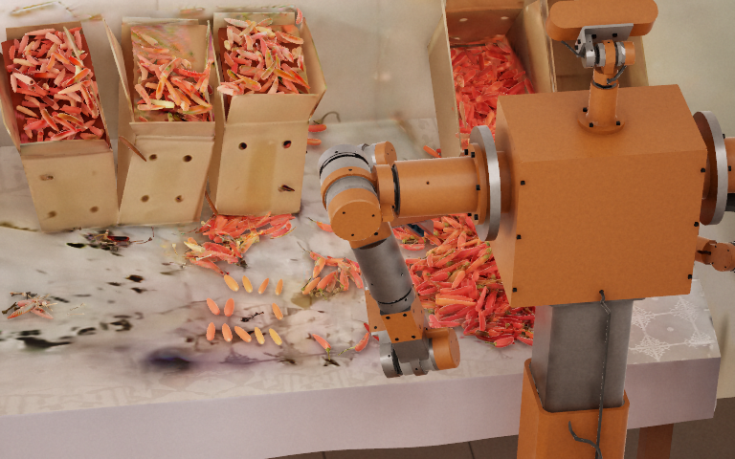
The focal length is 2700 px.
range to the full brown cardboard box seen at (185,156)	4.6 meters
d(the surface at (233,455), the full brown cardboard box seen at (185,156))	0.6 meters
viewer distance to the surface at (428,162)	3.9 meters
the surface at (721,144) ↔ the surface at (428,162) distance	0.4 meters
range to the surface at (721,144)	3.9 meters
measured depth of the surface at (535,88)	4.7 meters
the surface at (245,213) z-depth	4.7 meters
